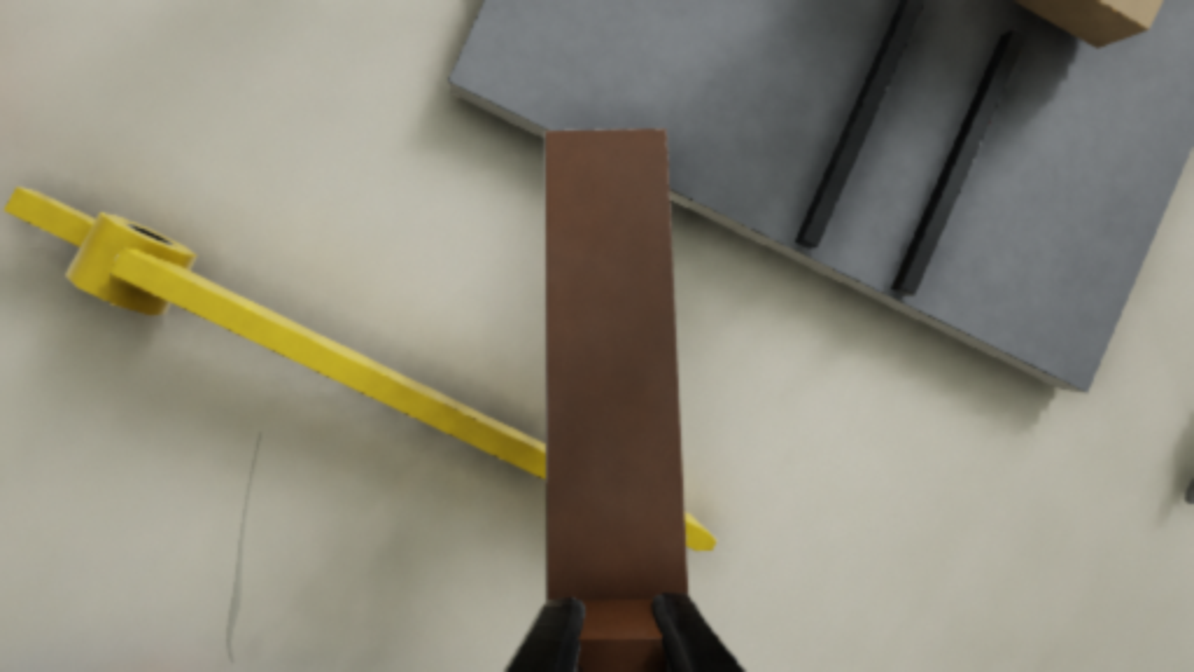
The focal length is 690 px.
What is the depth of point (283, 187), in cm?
17.1
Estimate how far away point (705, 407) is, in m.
0.187
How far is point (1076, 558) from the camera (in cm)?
20.4
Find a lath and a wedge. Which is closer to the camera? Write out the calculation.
Lath: pixel (138, 255), depth ≈ 14.4 cm
Wedge: pixel (607, 472), depth ≈ 12.1 cm
Comparison: 12.1 < 14.4
Closer: wedge
